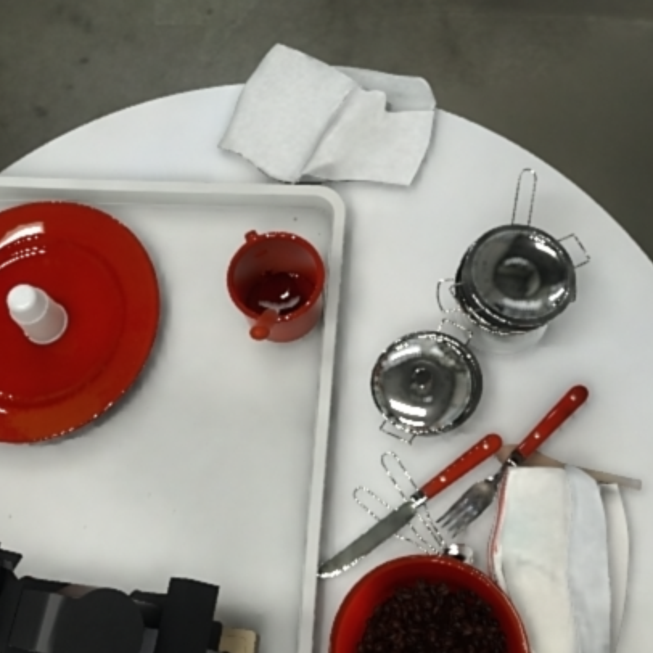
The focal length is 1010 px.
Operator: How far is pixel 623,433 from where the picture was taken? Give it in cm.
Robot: about 94.0 centimeters
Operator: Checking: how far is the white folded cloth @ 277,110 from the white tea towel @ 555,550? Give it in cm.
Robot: about 52.3 centimeters
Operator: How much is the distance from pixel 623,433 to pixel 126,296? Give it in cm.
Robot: about 49.6 centimeters
